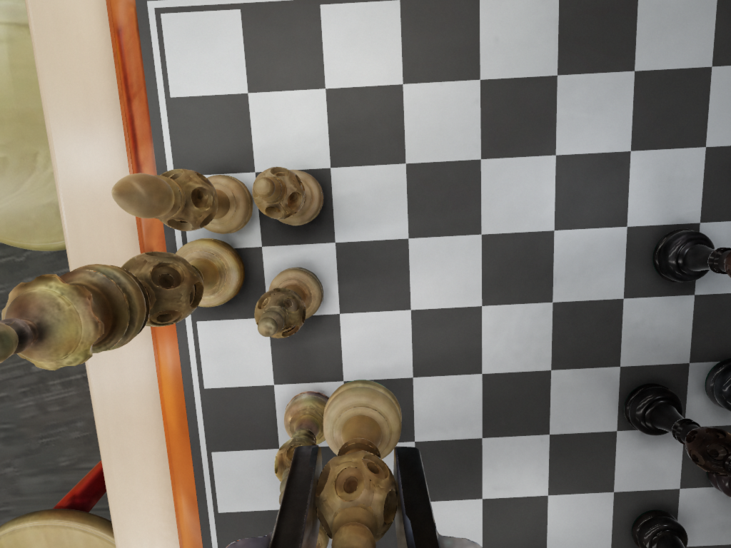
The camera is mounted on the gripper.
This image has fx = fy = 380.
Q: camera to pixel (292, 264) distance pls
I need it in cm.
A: About 20.6 centimetres
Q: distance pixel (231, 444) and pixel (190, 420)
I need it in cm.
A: About 2.7 centimetres
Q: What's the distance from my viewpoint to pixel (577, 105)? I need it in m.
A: About 0.195 metres
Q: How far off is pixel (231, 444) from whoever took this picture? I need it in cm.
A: About 22.0 centimetres
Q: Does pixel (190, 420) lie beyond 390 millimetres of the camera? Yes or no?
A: No
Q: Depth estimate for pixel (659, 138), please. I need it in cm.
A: About 19.7 centimetres
